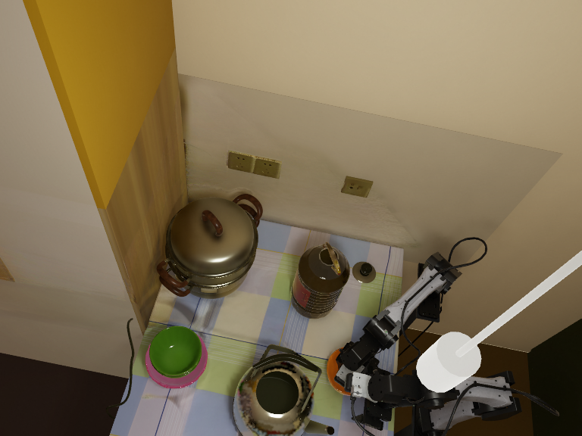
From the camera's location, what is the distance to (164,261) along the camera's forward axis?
1583mm

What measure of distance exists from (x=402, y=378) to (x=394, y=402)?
0.186 feet

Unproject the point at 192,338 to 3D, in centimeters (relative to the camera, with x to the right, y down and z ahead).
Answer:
(-29.9, 36.6, 159.9)

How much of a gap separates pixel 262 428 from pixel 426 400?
1.564 ft

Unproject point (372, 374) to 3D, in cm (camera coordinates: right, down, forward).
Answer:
(19.8, 38.0, 128.5)

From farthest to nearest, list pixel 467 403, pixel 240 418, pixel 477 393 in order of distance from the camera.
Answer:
pixel 240 418 → pixel 467 403 → pixel 477 393

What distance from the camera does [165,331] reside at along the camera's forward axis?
62.07 inches

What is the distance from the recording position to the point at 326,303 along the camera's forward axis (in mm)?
1641

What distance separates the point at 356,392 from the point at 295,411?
0.263 m

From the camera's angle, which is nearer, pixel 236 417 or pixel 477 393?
pixel 477 393

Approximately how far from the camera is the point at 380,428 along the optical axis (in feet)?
4.132

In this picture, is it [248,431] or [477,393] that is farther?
[248,431]

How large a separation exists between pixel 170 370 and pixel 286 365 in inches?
14.21

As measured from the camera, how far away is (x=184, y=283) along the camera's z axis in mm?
1552

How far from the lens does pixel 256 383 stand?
143.5 cm

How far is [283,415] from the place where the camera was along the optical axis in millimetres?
1396

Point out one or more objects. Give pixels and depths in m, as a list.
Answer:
- steel steamer tier (223, 279): 1.601 m
- steel kettle (277, 409): 1.593 m
- green bowl (185, 352): 1.612 m
- steel steamer lid (205, 226): 1.571 m

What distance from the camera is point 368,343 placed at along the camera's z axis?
141.6 cm
